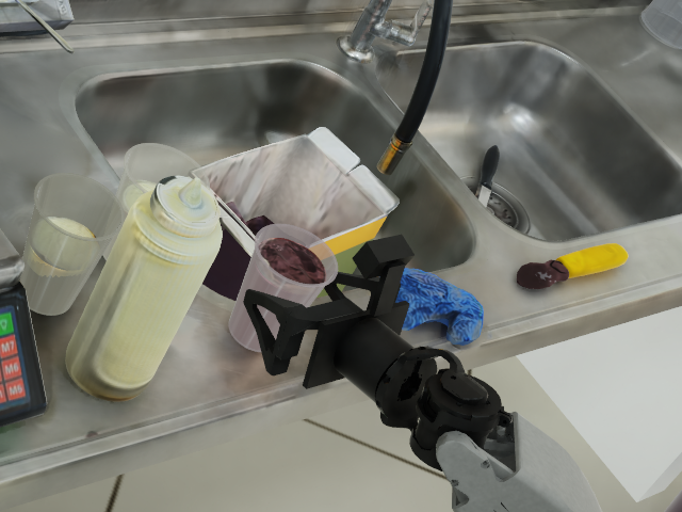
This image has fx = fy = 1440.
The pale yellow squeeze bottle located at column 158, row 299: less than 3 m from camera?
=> Yes.
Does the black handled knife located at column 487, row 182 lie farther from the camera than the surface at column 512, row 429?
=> Yes.
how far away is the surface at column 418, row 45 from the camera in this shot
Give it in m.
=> 1.86 m.
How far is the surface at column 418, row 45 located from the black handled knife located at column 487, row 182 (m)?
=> 0.21 m.
